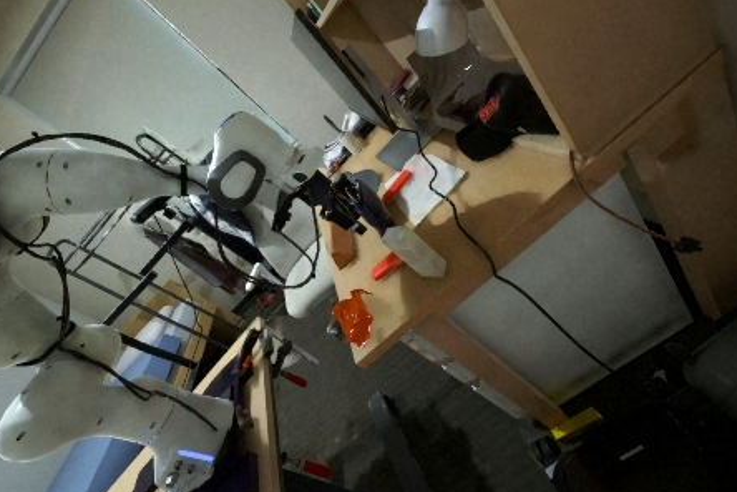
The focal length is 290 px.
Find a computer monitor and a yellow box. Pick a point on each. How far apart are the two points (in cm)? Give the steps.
Computer monitor: pixel (362, 90), depth ≈ 68.1 cm
Yellow box: pixel (581, 426), depth ≈ 81.1 cm
Difference in the image plane ≈ 108.7 cm
Depth difference = 81.1 - 68.1 = 13.0 cm
Total distance = sqrt(difference in the image plane^2 + depth difference^2) = sqrt(108.7^2 + 13.0^2) = 109.5 cm
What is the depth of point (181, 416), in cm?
62.2
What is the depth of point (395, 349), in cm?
146.3
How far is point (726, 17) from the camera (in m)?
0.417
